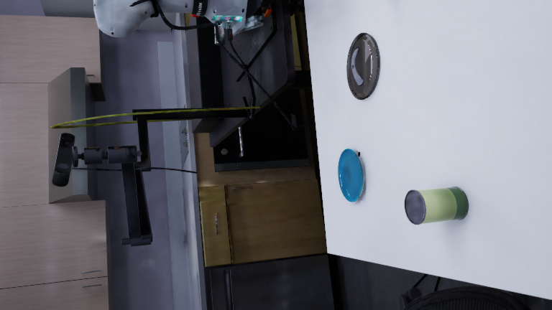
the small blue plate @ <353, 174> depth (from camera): 833 millimeters.
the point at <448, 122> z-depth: 573 millimeters.
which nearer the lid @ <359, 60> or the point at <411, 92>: The point at <411, 92>.
